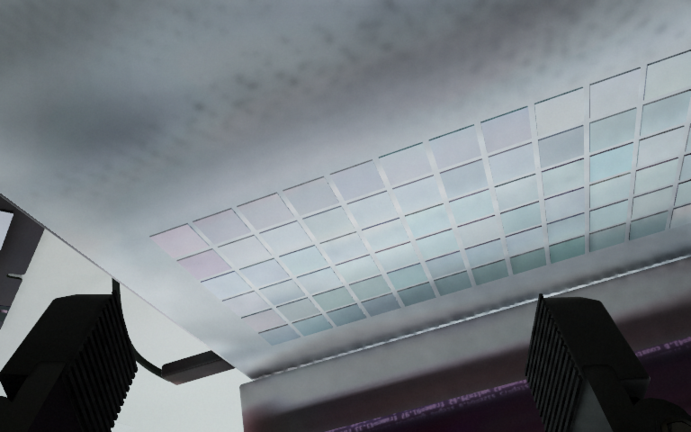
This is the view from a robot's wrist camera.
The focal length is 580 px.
State the distance between the gripper fingertips and the spot at x=533, y=135. (Unit: millimeters) Reply in plain English. Measured from the fingertips, the spot at x=533, y=135 is 137 mm away.
From the jaws, how far left or right is the spot at x=186, y=210 in millimeters? Reply in plain English. Laterally, the spot at x=186, y=210 lies away from the gripper tips by 55 mm to the left.
Compute the distance between the fingertips and the spot at x=175, y=113. (Unit: millimeters) Reply in plain English. The distance separating the spot at x=175, y=113 from the fingertips is 105 mm.
Tell me how much farther the gripper must advance to line up with the spot at x=186, y=210. (Unit: millimeters) Reply in plain English. Along the gripper's pointing direction, the spot at x=186, y=210 lies ahead of the fingertips by 108 mm.
